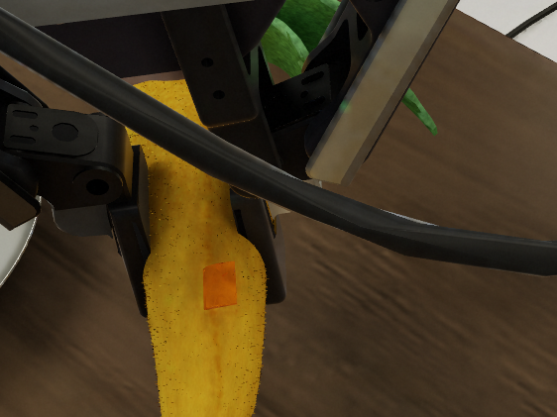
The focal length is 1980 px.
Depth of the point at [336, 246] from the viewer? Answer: 0.539 m
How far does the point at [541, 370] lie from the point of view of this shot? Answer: 0.499 m
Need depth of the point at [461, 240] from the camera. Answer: 0.273 m
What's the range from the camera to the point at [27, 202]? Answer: 0.424 m
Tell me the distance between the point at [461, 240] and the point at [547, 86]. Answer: 0.305 m
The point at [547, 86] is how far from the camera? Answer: 0.571 m
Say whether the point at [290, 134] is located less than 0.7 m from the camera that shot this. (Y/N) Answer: Y
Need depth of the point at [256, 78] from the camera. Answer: 0.414 m
